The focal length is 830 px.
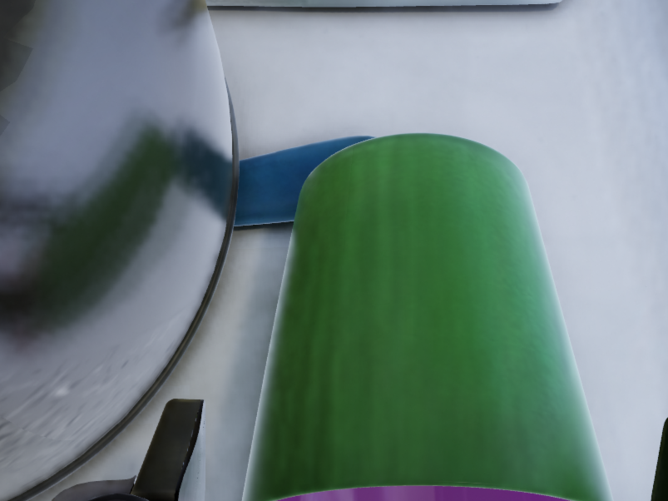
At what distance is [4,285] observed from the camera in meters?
0.131

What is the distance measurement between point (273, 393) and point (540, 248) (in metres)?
0.067

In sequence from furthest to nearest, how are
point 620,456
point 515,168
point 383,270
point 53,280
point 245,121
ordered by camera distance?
point 245,121, point 620,456, point 515,168, point 383,270, point 53,280

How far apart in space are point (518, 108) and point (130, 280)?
0.487 ft

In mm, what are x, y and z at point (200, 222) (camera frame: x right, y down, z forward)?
(-31, -6, 190)

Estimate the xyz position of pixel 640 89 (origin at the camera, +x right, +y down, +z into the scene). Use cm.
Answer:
(9.4, -4.9, 25.9)

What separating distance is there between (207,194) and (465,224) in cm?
5.9

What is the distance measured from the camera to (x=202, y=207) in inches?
7.42

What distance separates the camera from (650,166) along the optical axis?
25.0cm

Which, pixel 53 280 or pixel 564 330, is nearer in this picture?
pixel 53 280

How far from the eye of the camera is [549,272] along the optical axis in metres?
0.184

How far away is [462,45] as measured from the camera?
0.880ft

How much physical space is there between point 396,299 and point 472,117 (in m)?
0.113

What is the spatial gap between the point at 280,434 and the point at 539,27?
17.5 centimetres

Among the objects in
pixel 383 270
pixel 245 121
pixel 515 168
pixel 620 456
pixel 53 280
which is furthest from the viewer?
pixel 245 121

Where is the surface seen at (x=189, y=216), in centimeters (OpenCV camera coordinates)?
(-3.1, -0.7, 17.9)

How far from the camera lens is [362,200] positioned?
17.9cm

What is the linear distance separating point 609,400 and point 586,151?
7.7 cm

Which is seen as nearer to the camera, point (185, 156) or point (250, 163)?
point (185, 156)

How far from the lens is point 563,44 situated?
27.2cm

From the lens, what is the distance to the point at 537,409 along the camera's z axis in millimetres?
152

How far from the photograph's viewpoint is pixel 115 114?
14.0cm

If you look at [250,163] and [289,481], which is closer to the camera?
[289,481]
